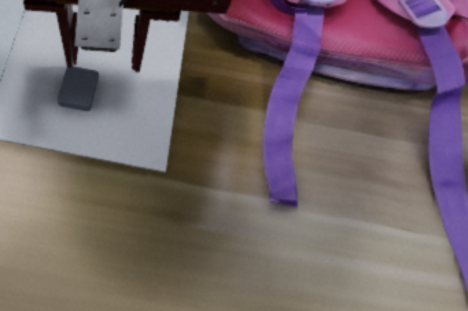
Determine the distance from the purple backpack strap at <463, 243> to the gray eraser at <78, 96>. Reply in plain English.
The gray eraser at <78, 96> lies at a distance from the purple backpack strap at <463, 243> of about 33.1 cm.

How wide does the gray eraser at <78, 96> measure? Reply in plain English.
The estimated width of the gray eraser at <78, 96> is 2.8 cm.

